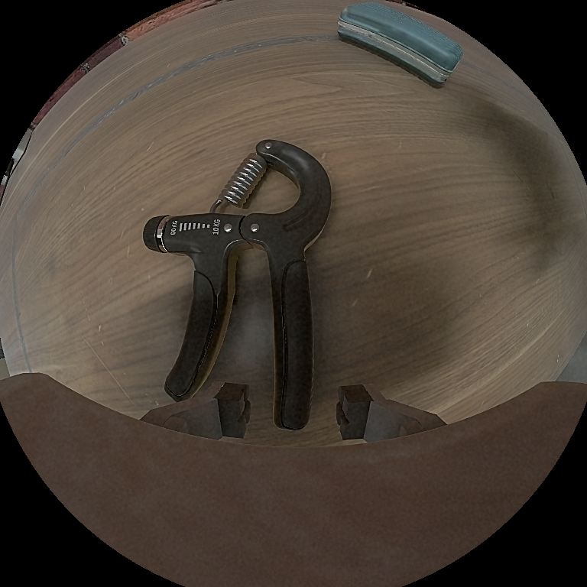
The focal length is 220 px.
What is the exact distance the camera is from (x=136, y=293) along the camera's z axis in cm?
11.7

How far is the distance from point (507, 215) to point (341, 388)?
20.0 cm

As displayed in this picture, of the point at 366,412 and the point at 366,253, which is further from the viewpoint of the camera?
the point at 366,253

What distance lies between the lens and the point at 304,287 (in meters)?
0.10

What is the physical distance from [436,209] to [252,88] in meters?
0.16

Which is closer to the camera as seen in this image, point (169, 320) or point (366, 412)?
point (366, 412)

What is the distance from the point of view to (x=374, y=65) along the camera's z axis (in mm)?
107

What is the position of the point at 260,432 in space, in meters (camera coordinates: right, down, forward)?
(-0.022, 0.091, 0.120)

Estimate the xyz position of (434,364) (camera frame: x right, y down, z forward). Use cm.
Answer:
(9.4, 4.7, 11.8)

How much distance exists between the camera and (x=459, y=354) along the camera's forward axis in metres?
0.12

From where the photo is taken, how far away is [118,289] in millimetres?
116

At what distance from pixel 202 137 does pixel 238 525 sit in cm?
17.6

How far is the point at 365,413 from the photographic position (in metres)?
0.07

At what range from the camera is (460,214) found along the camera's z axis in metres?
0.11

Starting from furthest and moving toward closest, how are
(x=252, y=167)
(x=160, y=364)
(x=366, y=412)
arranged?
1. (x=160, y=364)
2. (x=252, y=167)
3. (x=366, y=412)

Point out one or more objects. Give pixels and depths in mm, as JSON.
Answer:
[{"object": "black grip strengthener", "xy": [303, 221], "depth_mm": 97}]

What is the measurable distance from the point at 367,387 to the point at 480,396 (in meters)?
0.14

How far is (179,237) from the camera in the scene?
95mm
